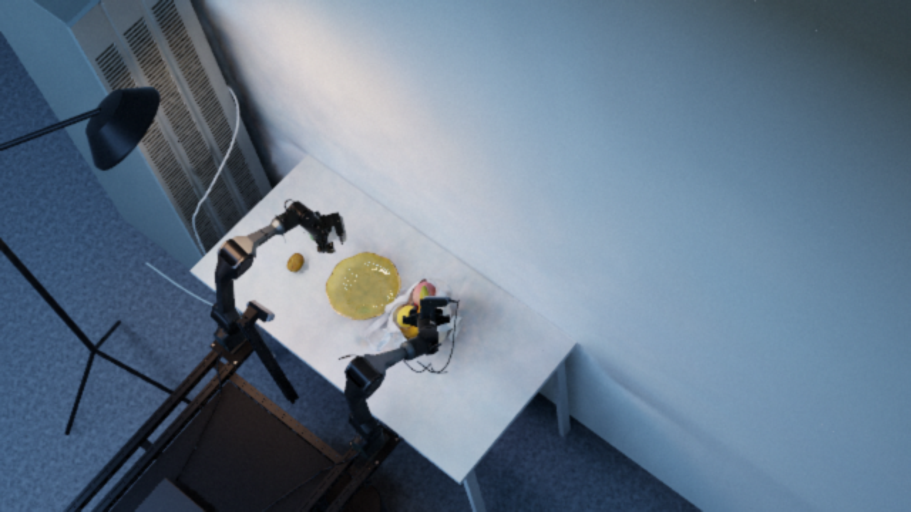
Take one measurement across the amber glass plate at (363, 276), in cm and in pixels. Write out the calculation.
Actual size ≈ 24.1 cm
Opposite edges: (328, 300), (397, 273)
Size in the image = √((397 - 328)² + (300 - 273)²) = 74 px
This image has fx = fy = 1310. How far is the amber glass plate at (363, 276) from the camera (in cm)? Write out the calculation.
Depth = focal length · actual size / size in the image = 1310 · 24.1 / 74 = 426.6 cm
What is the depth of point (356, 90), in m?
3.806
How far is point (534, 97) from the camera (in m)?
3.049
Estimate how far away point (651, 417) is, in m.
4.219
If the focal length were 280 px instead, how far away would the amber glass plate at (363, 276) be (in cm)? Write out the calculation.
Depth = focal length · actual size / size in the image = 280 · 24.1 / 74 = 91.2 cm
